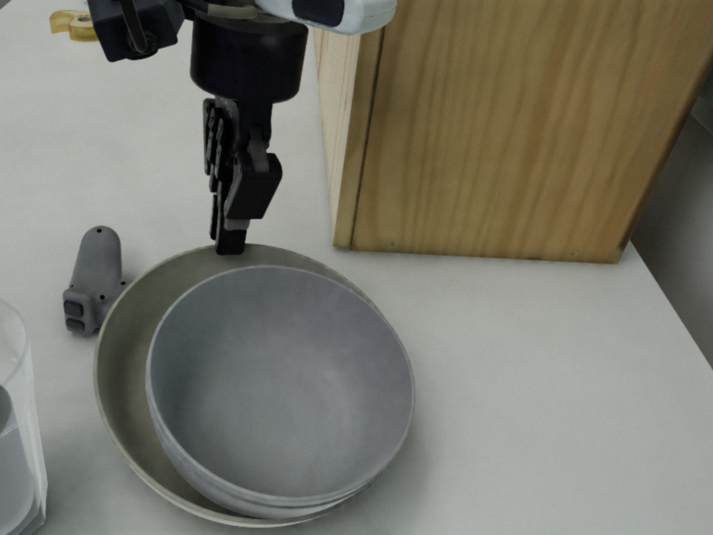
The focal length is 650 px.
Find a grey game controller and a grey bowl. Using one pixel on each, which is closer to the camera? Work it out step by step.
Grey game controller: pixel (99, 259), depth ≈ 55.5 cm
Grey bowl: pixel (300, 413), depth ≈ 46.6 cm
Compare the depths: 46.6 < 55.5
Closer: grey bowl
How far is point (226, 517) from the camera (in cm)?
37.6
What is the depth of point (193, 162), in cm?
77.4
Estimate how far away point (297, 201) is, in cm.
72.9
